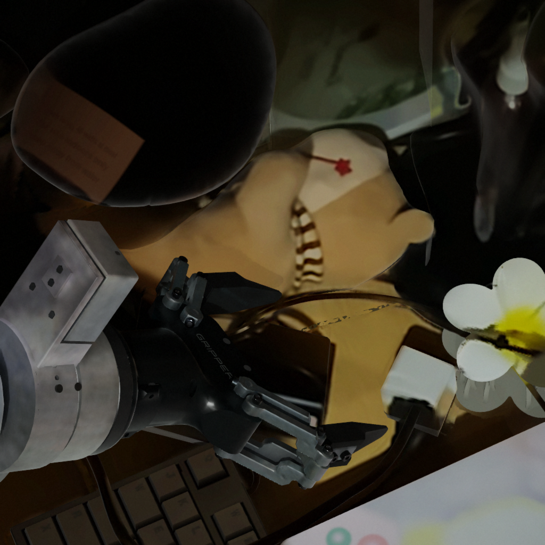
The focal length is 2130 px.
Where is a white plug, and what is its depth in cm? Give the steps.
Pixel: (427, 377)
Opposite edges: (386, 377), (451, 403)
Size in pixels = √((451 - 386)² + (403 - 377)²) = 70 px
Real size ≈ 4.2 cm
Distance from the camera = focal length × real size / size in pixels = 2130 × 4.2 / 70 = 127.8 cm
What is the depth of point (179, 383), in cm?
105.4
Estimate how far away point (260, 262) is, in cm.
124.2
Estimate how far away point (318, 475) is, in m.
1.083
